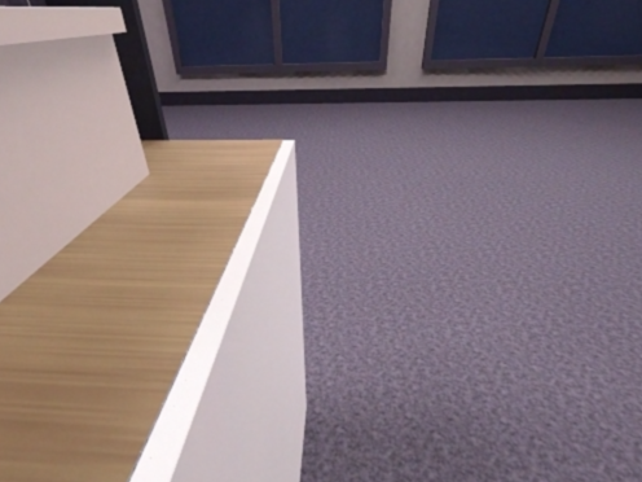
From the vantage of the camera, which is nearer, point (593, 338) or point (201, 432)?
point (201, 432)

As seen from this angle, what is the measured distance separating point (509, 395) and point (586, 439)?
122mm

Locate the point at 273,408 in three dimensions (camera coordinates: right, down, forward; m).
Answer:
(-0.037, 0.131, 0.286)

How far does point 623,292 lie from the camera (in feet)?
3.10

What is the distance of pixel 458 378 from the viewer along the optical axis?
71.8 cm

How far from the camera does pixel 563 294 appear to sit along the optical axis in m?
0.94

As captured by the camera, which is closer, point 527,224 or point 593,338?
point 593,338

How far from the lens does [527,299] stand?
92.1 cm

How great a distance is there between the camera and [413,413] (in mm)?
653

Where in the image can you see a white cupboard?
[232, 443]

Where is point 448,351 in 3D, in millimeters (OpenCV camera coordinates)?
(261, 230, 778)

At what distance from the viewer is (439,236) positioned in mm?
1185

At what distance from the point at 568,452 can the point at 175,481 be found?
70.5cm

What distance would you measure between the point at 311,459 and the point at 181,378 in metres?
0.54

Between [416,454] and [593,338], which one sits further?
[593,338]

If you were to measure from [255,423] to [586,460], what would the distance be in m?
0.63

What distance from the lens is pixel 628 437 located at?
24.42 inches

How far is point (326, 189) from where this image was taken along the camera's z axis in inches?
59.42
